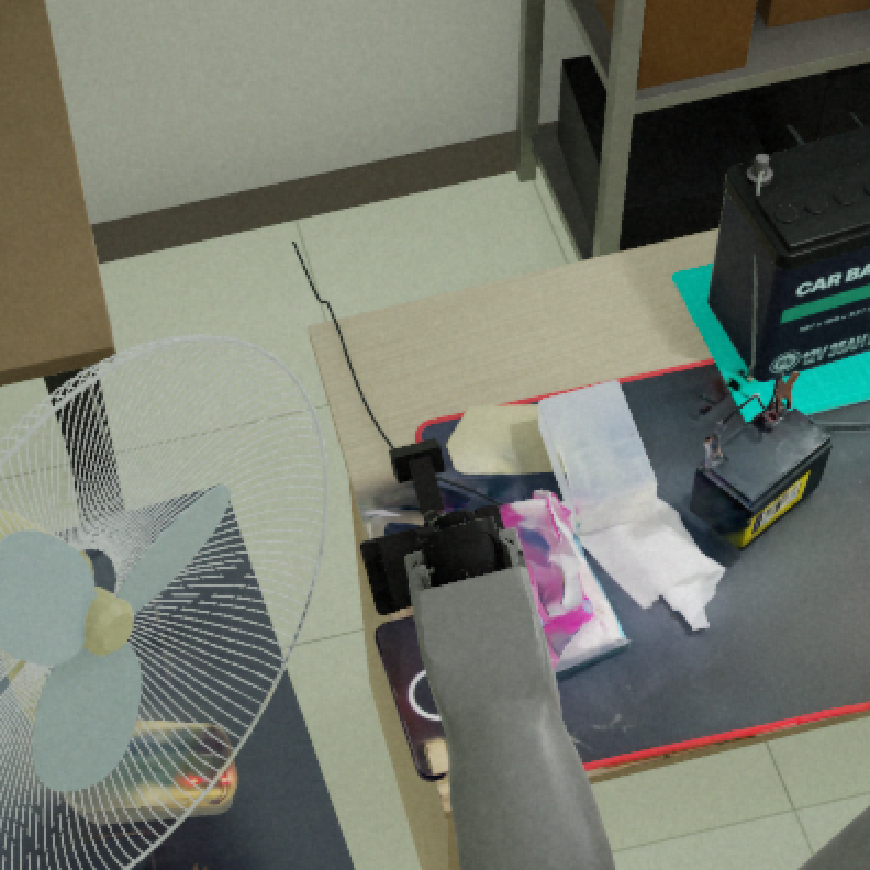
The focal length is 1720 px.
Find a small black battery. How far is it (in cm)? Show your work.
Position in the image: (783, 447)
Edge pixels: (696, 516), (810, 419)
Span in pixels = √((810 - 696)² + (516 - 419)²) = 150 px
Physical span ≈ 13.9 cm
Depth = focal length × physical span / span in pixels = 1720 × 13.9 / 150 = 159.4 cm
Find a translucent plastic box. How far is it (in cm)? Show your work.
Position in the image: (618, 493)
Edge pixels: (576, 391), (621, 524)
Span in pixels = √((621 - 576)² + (524 - 391)²) = 140 px
Physical span ≈ 14.4 cm
Depth = focal length × physical span / span in pixels = 1720 × 14.4 / 140 = 176.9 cm
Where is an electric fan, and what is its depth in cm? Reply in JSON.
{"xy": [38, 578], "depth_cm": 138.9}
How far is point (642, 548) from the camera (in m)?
1.645
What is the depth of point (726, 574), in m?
1.628
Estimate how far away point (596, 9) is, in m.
2.477
